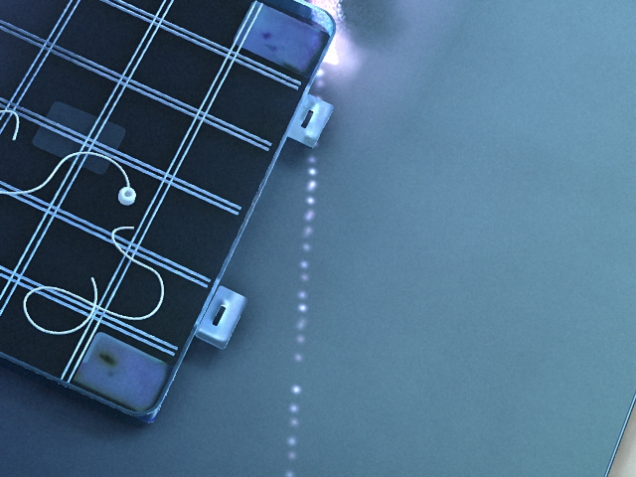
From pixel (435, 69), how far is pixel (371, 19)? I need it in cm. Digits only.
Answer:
3.1
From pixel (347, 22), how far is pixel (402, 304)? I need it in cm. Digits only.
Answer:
11.7
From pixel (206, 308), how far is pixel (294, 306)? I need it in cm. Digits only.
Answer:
3.4
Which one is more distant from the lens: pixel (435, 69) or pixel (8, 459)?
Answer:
pixel (435, 69)
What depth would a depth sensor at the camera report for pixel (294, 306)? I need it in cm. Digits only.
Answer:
68.3
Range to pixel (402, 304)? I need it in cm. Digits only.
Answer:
69.1
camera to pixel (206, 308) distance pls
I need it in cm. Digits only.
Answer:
66.4
